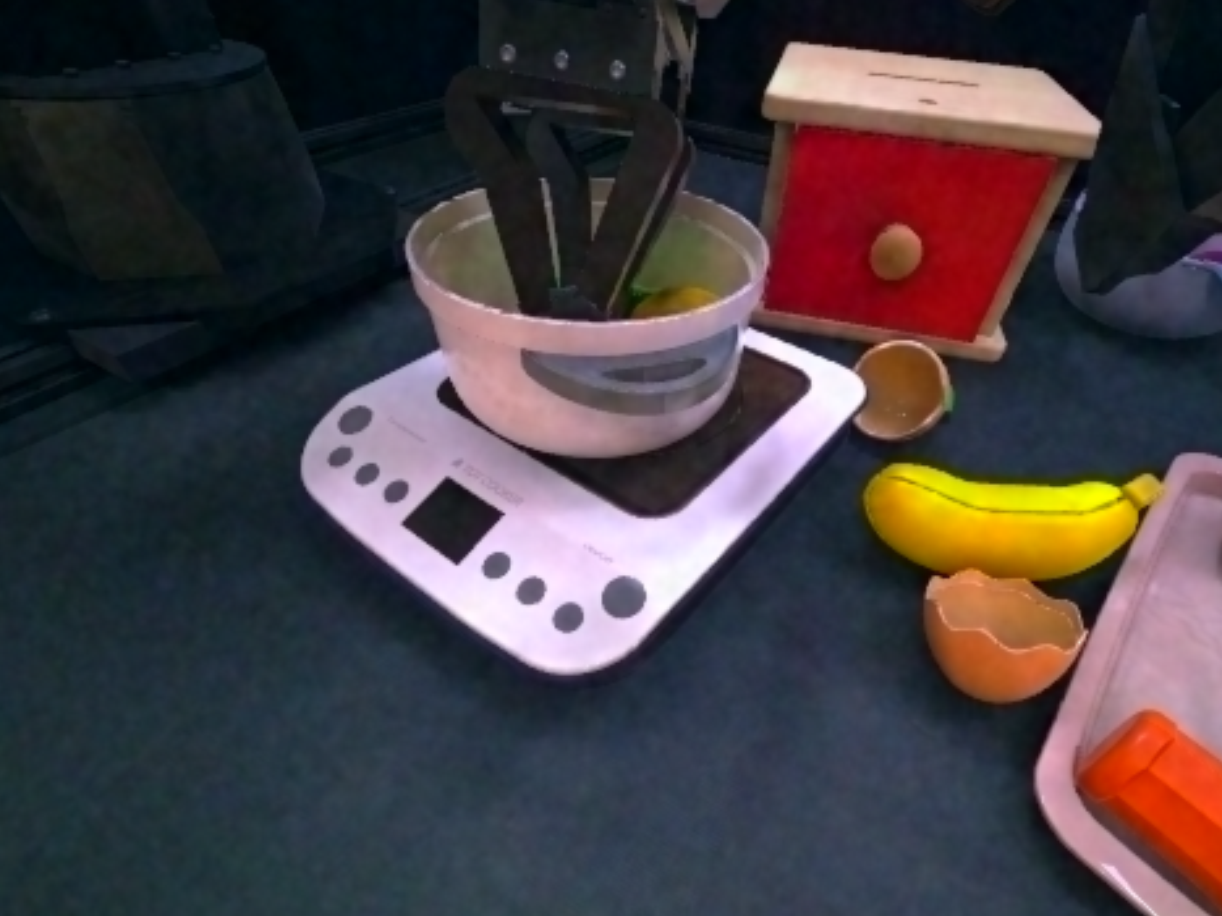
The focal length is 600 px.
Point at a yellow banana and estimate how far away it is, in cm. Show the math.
Pixel: (938, 532)
Opposite edges: (868, 517), (1135, 529)
Apparent size = sqrt((1135 - 868)^2 + (529 - 517)^2) = 267 px
Real size: about 8.7 cm
Depth = focal length * real size / apparent size = 600 * 8.7 / 267 = 19.6 cm
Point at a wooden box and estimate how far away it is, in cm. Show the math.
Pixel: (925, 231)
Opposite edges: (767, 188), (1048, 219)
Apparent size = sqrt((1048 - 767)^2 + (219 - 188)^2) = 283 px
Real size: about 13.4 cm
Depth = focal length * real size / apparent size = 600 * 13.4 / 283 = 28.4 cm
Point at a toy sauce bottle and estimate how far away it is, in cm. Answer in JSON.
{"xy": [1168, 812], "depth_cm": 14.6}
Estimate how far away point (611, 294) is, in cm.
16.2
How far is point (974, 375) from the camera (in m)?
0.325
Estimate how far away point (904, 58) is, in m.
0.352
